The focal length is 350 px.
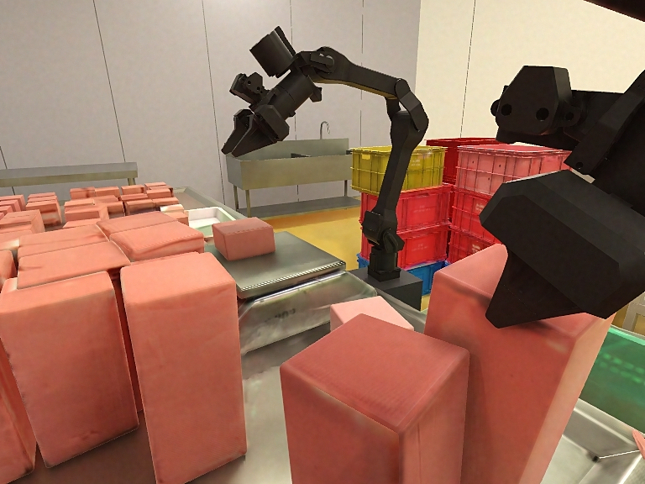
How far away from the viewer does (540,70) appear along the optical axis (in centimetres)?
16.7

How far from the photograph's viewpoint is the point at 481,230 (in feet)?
6.31

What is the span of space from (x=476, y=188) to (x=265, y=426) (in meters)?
1.85

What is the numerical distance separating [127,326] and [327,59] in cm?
54.7

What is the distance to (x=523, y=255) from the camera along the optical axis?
0.470 ft

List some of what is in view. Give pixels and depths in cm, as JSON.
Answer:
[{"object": "pink block", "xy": [129, 225], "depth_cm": 49.7}]

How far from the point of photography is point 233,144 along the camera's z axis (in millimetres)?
693

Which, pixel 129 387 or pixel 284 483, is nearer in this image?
pixel 284 483

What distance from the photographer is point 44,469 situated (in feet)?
1.19

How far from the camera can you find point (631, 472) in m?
0.33

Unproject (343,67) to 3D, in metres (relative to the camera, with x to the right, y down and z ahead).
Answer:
(0.040, -0.336, 0.671)

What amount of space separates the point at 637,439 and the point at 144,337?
1.619 ft

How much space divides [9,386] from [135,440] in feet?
0.45

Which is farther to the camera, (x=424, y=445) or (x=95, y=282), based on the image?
(x=95, y=282)

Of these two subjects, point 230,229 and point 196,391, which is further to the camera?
point 230,229

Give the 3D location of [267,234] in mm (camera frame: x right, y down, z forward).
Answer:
(-98, -14, 623)

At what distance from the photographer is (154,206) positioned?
1304 mm

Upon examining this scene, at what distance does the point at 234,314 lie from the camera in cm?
32.1
